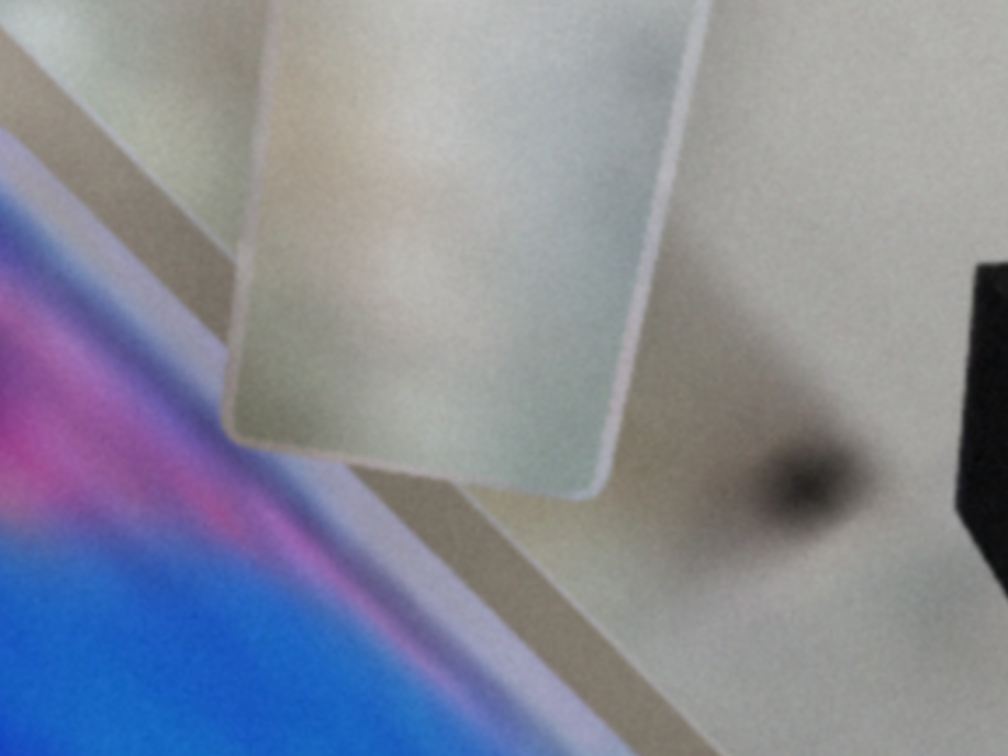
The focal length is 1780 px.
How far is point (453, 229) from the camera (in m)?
0.153
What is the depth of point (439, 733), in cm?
15.8
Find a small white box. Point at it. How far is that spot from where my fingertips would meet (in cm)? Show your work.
Where the fingertips would meet: pixel (447, 402), depth ≈ 8.2 cm
Small white box: pixel (390, 176), depth ≈ 15.1 cm
Forward = object depth − fingertip depth = 15.1 − 8.2 = 6.9 cm
Right of the fingertips ≈ -0.4 cm
Down from the fingertips ≈ -1.9 cm
Distance = √(forward² + right² + down²) = √(6.9² + (-0.4)² + (-1.9)²) = 7.2 cm
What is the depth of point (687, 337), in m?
0.171
